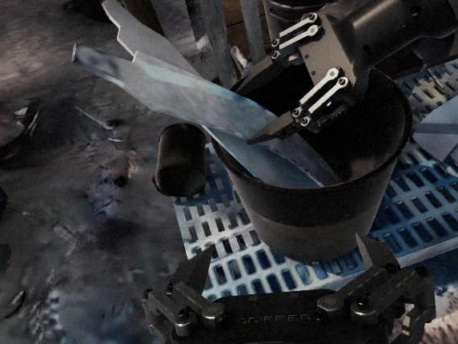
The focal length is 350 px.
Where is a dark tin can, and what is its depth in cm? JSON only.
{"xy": [183, 152], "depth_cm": 51.1}
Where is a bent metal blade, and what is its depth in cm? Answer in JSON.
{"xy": [158, 75], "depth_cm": 30.7}
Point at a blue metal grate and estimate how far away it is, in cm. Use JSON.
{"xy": [346, 274], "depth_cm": 42.4}
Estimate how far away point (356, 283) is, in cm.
15.8
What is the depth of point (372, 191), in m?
0.330
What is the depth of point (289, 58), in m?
0.359
